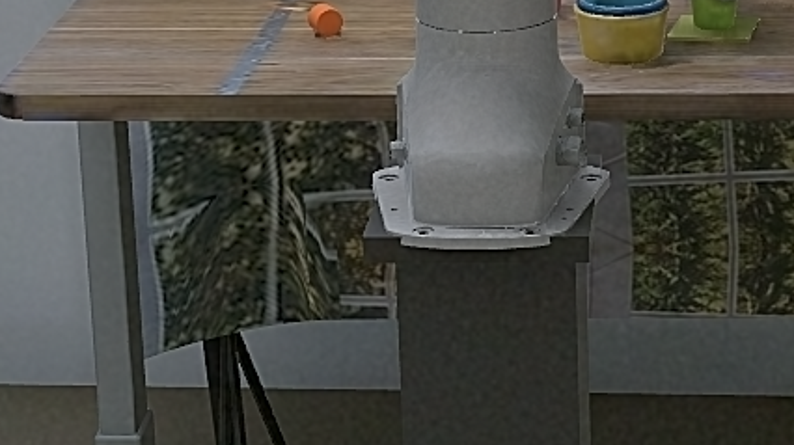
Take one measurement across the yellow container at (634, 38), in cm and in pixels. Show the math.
True size ≈ 7.8 cm
Edge pixels: (580, 34), (665, 33)
Size in the image = √((665 − 580)² + (34 − 33)²) = 85 px
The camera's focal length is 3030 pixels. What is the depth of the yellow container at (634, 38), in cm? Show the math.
Distance = focal length × true size / size in the image = 3030 × 7.8 / 85 = 278.0 cm
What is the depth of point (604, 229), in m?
3.521
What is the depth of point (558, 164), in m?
2.317
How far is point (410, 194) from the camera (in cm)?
230.9
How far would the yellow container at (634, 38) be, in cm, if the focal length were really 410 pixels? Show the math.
Distance = focal length × true size / size in the image = 410 × 7.8 / 85 = 37.6 cm
